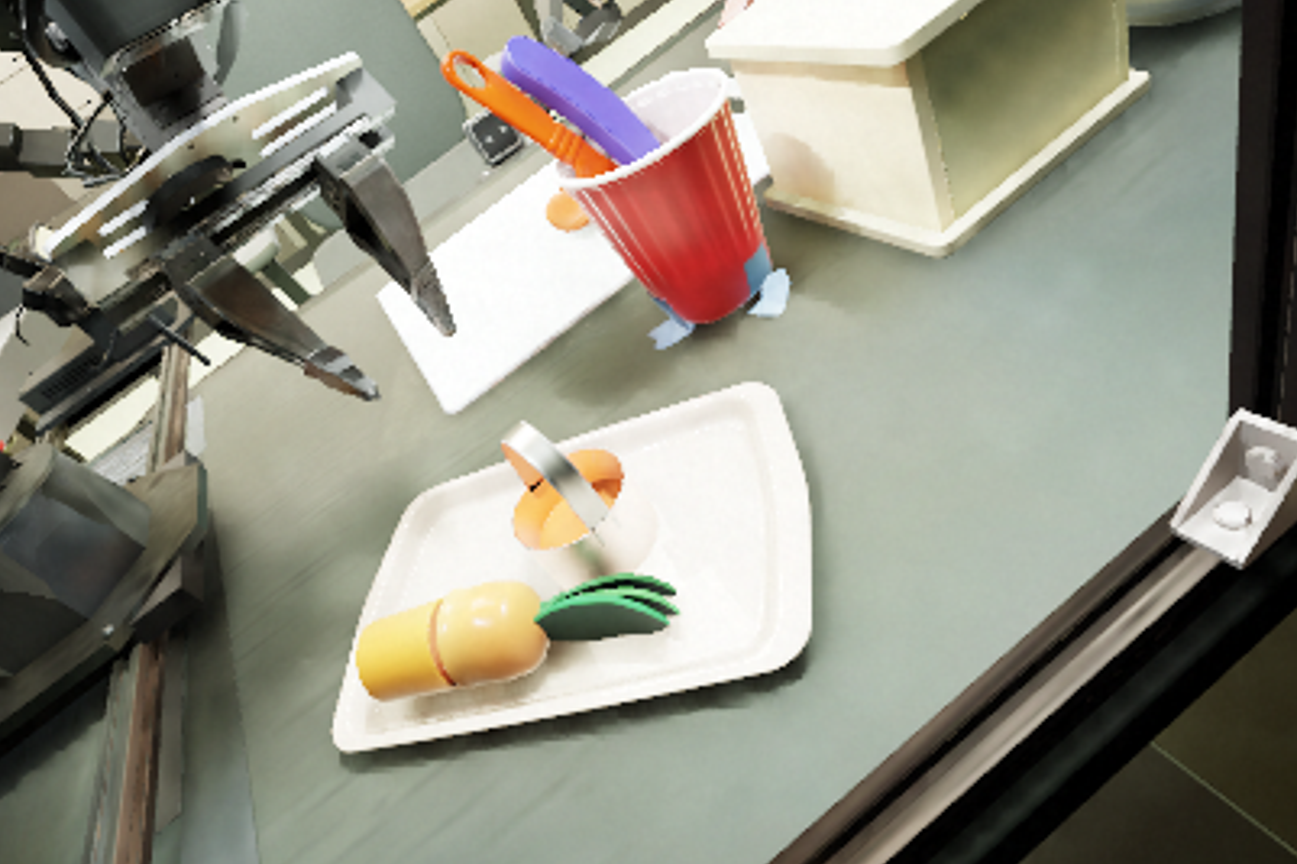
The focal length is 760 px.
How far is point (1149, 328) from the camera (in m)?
0.292
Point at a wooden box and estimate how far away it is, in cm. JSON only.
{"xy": [868, 69], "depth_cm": 34.2}
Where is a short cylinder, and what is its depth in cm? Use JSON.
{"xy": [629, 529], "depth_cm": 31.6}
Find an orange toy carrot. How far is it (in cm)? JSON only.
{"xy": [515, 632], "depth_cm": 29.2}
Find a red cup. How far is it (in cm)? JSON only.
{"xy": [674, 189], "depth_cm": 36.3}
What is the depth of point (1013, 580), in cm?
25.0
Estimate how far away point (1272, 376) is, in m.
0.201
